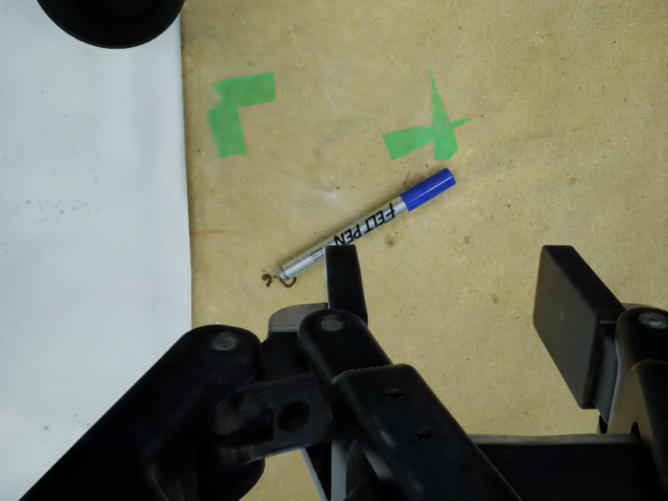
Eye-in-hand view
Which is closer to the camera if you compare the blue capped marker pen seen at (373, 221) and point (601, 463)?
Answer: Point (601, 463) is closer.
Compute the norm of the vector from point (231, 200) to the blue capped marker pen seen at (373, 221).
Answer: 11.6 cm
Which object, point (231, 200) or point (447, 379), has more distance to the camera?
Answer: My answer is point (447, 379).
